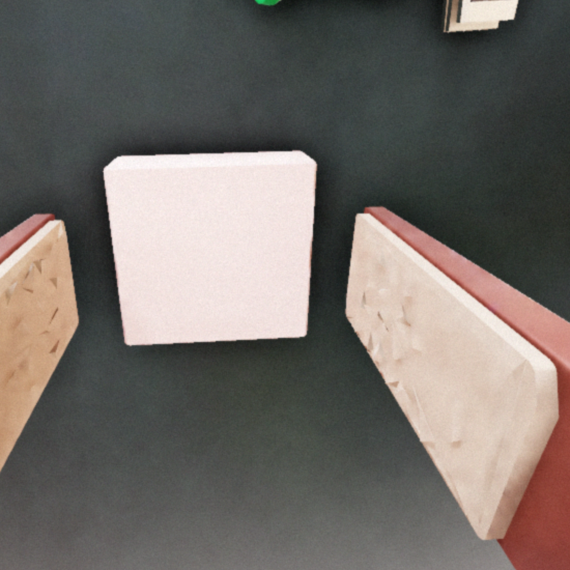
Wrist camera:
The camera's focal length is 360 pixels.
- please estimate depth for the point at (344, 193)
Tell me briefly.
- It's roughly 7.9cm from the lens.
- I'm trying to figure out if the point at (311, 392) or the pale pink square block at (184, 276) is closer to the camera. Which? Tell me briefly.
- The pale pink square block at (184, 276) is the nearer one.
- Not the pixel distance, the real one: how far is the pale pink square block at (184, 276) from the point at (543, 211)? Tell me briefly.
- About 8.2cm apart.
- how far away is the point at (328, 70) from the camera in this shot
Tell me briefly.
- Somewhere near 6.4cm.
- Which one is farther, camera-wise: the point at (477, 216) or the point at (119, 215)? Tell me briefly.
- I'd go with the point at (477, 216).
- From where this photo was taken, how far away is the point at (543, 211)? Tell me briefly.
- Approximately 9.2cm.
- What is the distance between the point at (119, 215) and the point at (290, 121), measured point to point? Tell me briefly.
- roughly 3.8cm
